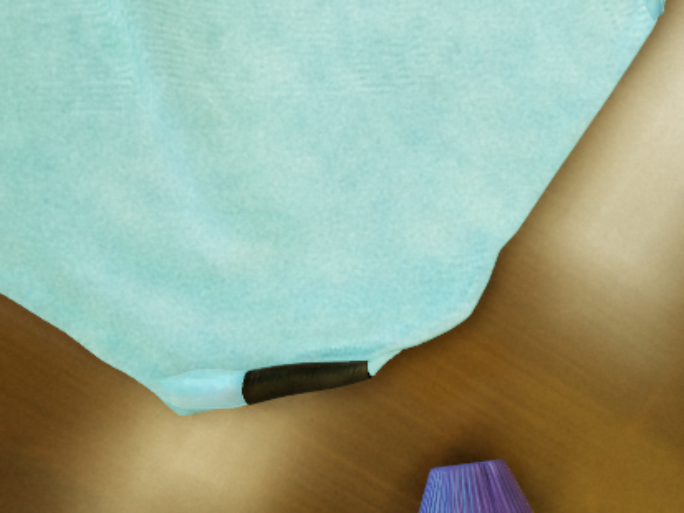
the light blue cloth at 255,28 z-depth ... 0.20 m.
point 25,38 range from camera ... 0.22 m.
farther of point 83,12 and point 602,38 ... Point 83,12.
point 25,38 → point 582,225 length ... 0.22 m.
point 120,153 to the light blue cloth at 255,28 dist ... 0.07 m.
camera depth of point 582,225 ... 0.18 m.
